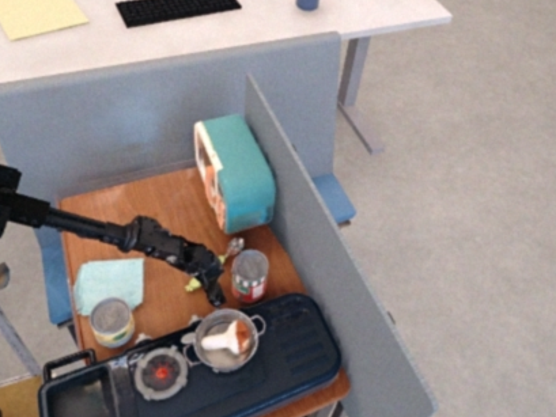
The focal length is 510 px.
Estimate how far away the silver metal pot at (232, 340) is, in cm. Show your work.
Actual size ≈ 10.3 cm
Edges: (194, 333), (256, 345)
Size in pixels = √((256 − 194)² + (345 − 333)²) = 63 px
Distance = focal length × actual size / size in pixels = 510 × 10.3 / 63 = 83.4 cm
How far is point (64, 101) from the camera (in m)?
1.05
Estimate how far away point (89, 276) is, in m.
0.96
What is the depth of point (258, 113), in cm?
104.4
